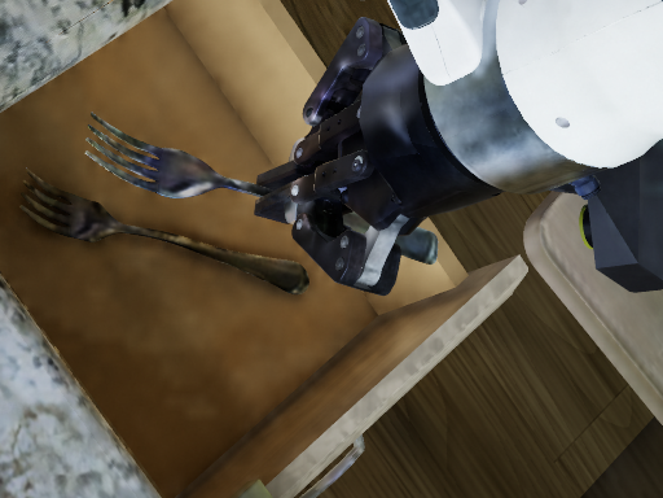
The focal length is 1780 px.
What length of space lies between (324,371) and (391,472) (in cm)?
92.1

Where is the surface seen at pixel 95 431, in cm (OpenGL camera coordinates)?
(-11.1, -8.6, -84.0)

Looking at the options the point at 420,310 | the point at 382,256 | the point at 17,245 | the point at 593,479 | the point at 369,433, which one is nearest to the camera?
the point at 382,256

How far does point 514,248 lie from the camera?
2.181 meters

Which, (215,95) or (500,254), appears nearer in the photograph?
(215,95)

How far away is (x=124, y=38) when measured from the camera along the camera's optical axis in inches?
42.93

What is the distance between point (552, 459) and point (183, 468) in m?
1.154

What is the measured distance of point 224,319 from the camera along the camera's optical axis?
3.550 ft

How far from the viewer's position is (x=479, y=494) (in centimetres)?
207.0

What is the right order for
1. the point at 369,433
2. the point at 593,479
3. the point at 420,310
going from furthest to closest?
the point at 593,479 → the point at 369,433 → the point at 420,310

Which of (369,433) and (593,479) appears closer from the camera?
(369,433)

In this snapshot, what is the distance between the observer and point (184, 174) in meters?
0.853

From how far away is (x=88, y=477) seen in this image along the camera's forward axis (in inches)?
32.78

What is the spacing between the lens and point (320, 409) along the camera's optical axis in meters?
1.028

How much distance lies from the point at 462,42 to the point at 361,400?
35.6 centimetres

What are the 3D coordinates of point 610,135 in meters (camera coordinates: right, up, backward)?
(0.103, 0.042, -0.660)

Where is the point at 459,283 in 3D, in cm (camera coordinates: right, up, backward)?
(7.7, -2.1, -107.3)

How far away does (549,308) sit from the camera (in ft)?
7.180

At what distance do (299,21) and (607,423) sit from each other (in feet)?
2.037

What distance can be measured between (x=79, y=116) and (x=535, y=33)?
18.35 inches

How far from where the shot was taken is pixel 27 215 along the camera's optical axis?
3.377ft

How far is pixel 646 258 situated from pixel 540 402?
1415mm
